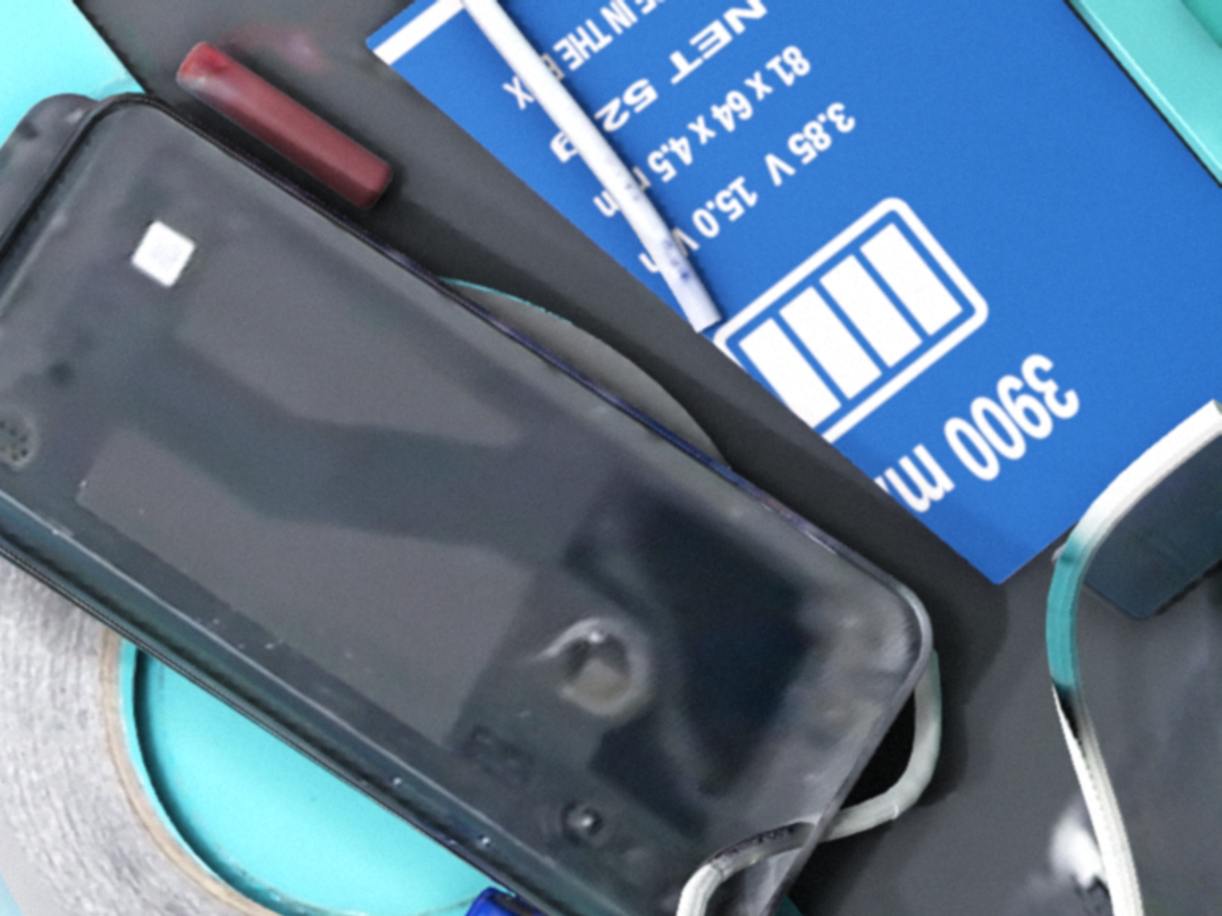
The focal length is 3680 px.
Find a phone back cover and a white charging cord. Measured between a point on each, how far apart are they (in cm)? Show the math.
Phone back cover: at (412, 642), depth ≈ 56.8 cm
White charging cord: at (1116, 864), depth ≈ 52.4 cm
Gap in the image plane ≈ 10.4 cm
Depth gap = 56.8 − 52.4 = 4.4 cm
Total distance = √(gap in the image plane² + depth gap²) = √(10.4² + 4.4²) = 11.3 cm
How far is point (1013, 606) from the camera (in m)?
0.601
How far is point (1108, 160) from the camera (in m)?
0.606
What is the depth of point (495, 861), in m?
0.563
